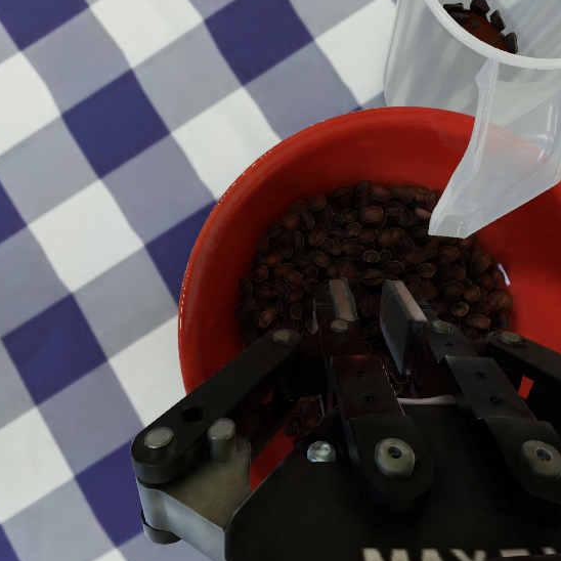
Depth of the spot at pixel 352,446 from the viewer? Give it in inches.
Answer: 3.0 in.
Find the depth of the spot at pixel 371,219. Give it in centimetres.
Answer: 18.0 cm.
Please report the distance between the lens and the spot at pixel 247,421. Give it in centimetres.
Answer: 10.3 cm.
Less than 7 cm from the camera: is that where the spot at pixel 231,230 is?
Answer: No.
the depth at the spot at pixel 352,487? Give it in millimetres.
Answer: 75 mm.
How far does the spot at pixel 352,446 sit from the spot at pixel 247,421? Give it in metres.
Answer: 0.034 m.
